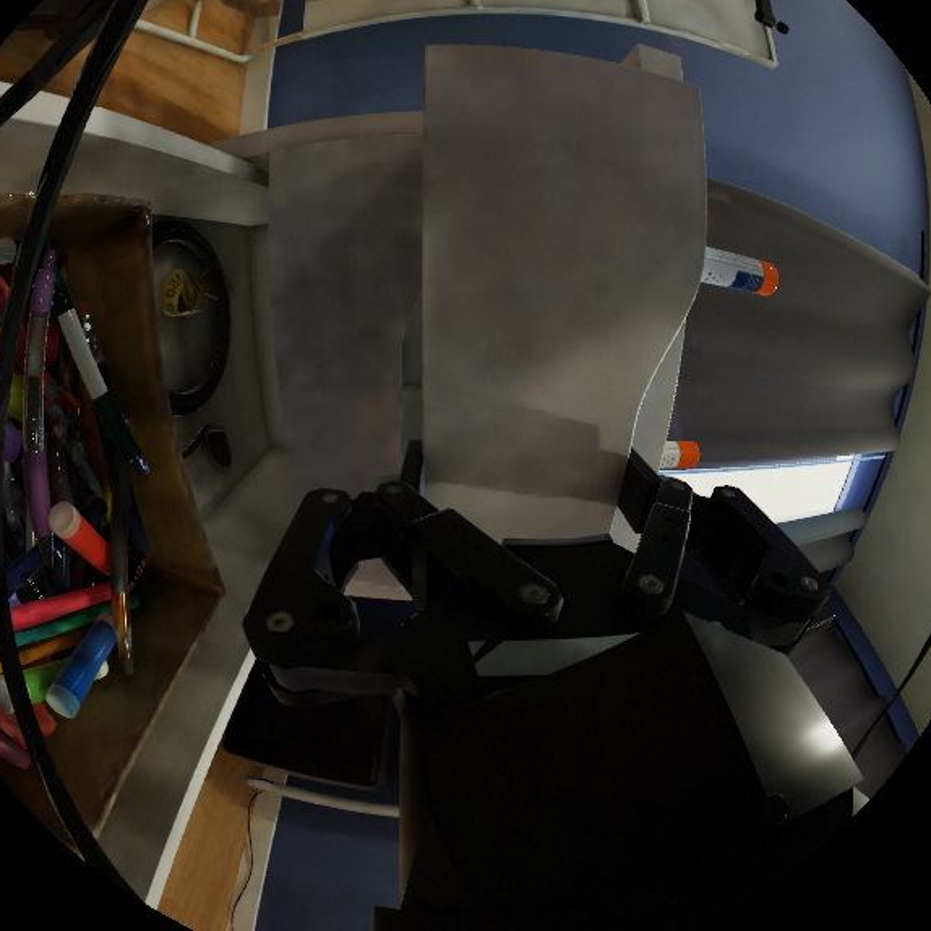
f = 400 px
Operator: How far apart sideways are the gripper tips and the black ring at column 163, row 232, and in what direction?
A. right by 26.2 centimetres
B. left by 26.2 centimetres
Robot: B
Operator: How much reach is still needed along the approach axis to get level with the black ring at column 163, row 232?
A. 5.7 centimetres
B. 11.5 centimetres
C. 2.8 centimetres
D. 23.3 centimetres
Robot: B
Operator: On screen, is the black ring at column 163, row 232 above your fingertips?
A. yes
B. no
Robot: A
